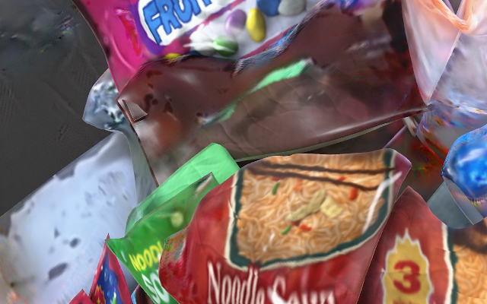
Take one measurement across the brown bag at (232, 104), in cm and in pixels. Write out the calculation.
Physical size ≈ 24.2 cm
Opposite edges: (136, 137), (407, 45)
Apparent size = √((407 - 136)² + (137 - 45)²) = 286 px
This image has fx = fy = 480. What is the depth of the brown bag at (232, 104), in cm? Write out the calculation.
Distance from the camera = focal length · physical size / apparent size = 480 · 24.2 / 286 = 40.6 cm
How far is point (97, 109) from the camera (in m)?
0.487
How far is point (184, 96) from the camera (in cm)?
41.3
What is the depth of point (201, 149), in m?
0.418
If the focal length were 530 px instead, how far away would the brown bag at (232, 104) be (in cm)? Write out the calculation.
Distance from the camera = focal length · physical size / apparent size = 530 · 24.2 / 286 = 44.8 cm
